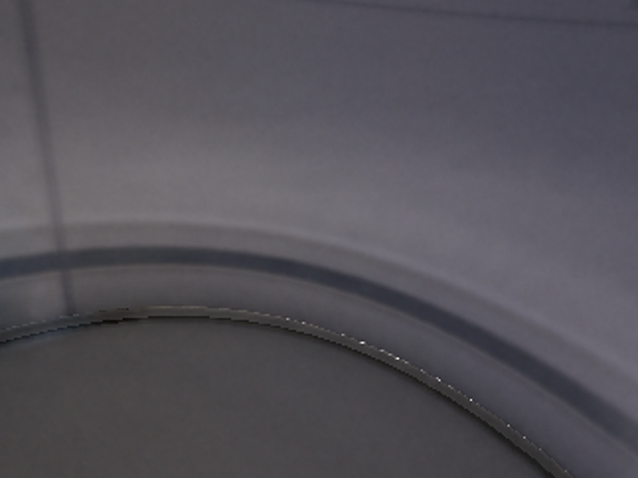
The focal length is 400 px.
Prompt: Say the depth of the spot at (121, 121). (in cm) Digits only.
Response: 6.2

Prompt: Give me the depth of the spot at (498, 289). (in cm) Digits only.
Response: 6.2

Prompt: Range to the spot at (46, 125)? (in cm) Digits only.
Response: 5.8

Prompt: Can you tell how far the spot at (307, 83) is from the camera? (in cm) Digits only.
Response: 6.2

